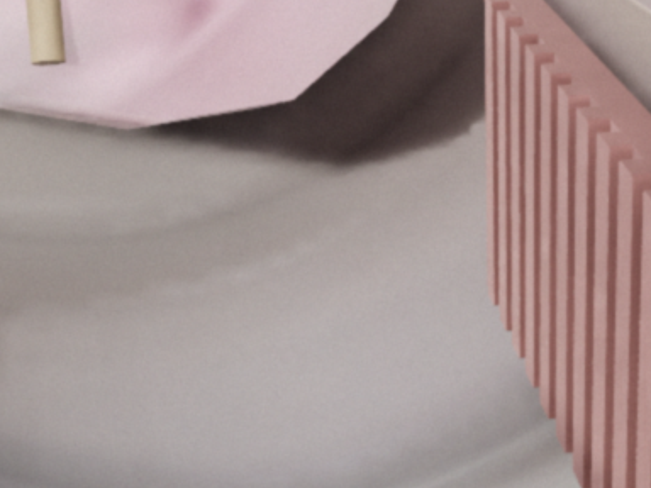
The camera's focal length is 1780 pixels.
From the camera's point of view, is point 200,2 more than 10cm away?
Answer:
yes
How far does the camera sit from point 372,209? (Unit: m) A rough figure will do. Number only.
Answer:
0.27
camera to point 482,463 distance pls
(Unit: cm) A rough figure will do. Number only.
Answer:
19
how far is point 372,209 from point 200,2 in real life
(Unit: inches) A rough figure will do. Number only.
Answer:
2
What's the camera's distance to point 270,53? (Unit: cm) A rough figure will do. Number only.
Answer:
23
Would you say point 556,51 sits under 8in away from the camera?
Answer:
yes
